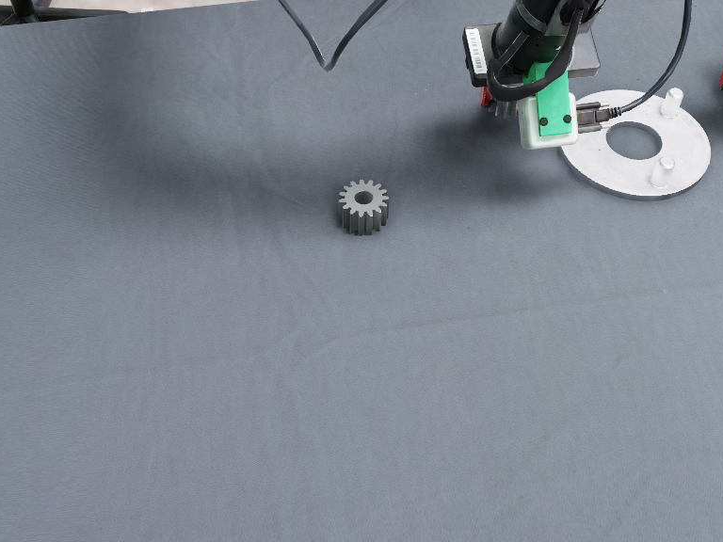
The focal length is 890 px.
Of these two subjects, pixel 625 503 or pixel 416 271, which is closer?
pixel 625 503

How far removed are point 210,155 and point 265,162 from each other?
0.169 feet

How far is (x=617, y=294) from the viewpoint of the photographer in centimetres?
71.5

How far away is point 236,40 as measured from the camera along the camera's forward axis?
90.5 centimetres

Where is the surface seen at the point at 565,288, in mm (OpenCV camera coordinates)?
(165, 14, 718)

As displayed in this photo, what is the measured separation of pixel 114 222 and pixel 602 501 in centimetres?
45.1

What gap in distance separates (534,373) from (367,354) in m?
0.13

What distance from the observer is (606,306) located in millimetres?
708

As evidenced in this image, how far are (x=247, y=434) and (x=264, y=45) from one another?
17.21 inches

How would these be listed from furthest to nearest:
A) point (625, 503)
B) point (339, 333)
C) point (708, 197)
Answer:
point (708, 197)
point (339, 333)
point (625, 503)

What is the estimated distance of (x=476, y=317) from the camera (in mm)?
700

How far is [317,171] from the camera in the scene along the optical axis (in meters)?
0.79

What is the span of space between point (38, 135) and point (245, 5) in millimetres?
266

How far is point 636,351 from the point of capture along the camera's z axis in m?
0.68

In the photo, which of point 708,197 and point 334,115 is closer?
point 708,197

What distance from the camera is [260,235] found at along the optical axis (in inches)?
29.46

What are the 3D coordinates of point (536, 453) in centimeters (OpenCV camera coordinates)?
(12.4, 12.9, 62.9)

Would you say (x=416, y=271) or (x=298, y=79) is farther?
(x=298, y=79)

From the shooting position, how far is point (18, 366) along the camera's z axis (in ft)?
2.19

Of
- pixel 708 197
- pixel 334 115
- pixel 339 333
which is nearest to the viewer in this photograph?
pixel 339 333

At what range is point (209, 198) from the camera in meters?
0.77

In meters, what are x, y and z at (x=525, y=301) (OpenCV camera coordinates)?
(0.131, 0.024, 0.710)

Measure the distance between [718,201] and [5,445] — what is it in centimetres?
61.4
